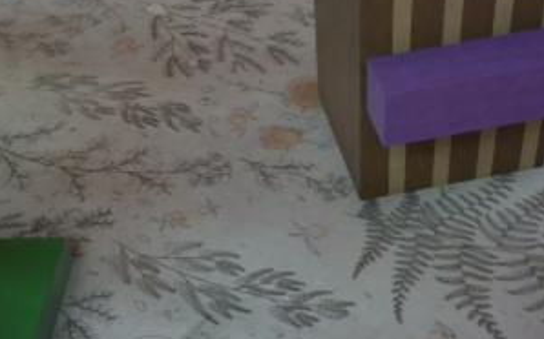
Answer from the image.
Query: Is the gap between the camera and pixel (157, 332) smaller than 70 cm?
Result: Yes
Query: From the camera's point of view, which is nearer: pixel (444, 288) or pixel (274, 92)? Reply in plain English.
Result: Pixel (444, 288) is nearer.
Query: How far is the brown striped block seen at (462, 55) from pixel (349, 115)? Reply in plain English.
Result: 6 cm
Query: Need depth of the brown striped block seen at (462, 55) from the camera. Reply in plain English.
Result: Maybe 33 cm.
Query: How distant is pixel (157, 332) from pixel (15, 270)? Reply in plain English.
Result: Just about 6 cm.
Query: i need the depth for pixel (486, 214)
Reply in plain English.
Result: About 38 cm.
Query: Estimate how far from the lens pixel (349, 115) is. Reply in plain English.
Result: It's roughly 37 cm from the lens.
